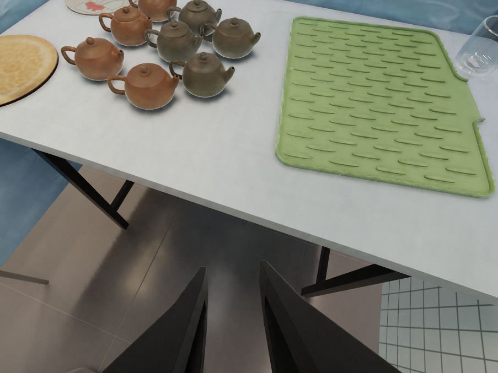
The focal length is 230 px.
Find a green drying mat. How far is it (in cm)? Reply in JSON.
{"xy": [335, 104], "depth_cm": 39.4}
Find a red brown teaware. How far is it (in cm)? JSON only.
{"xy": [87, 49], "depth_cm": 39.1}
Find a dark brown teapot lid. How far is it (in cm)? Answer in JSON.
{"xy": [196, 65], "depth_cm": 37.0}
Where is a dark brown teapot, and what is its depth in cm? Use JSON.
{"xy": [240, 46], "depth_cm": 42.6}
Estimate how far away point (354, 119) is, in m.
0.381
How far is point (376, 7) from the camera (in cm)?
52.0
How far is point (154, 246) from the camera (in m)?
1.036
